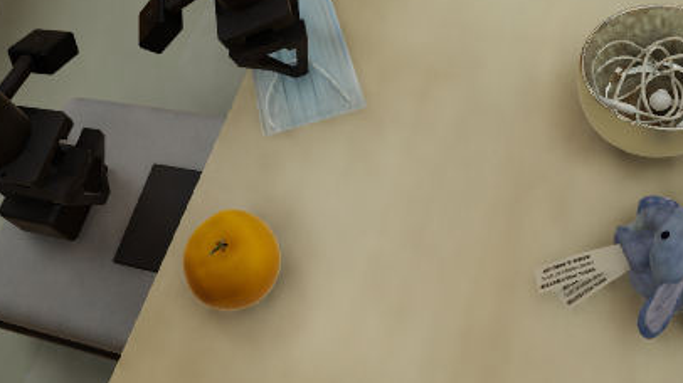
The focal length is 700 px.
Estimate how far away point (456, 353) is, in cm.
49.7
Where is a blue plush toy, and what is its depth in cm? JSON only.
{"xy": [675, 239], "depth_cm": 42.2}
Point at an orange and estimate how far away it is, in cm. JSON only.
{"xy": [238, 261], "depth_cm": 50.9}
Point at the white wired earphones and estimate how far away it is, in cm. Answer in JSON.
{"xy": [658, 103], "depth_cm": 52.8}
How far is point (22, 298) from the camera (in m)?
1.254
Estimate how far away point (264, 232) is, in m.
0.529
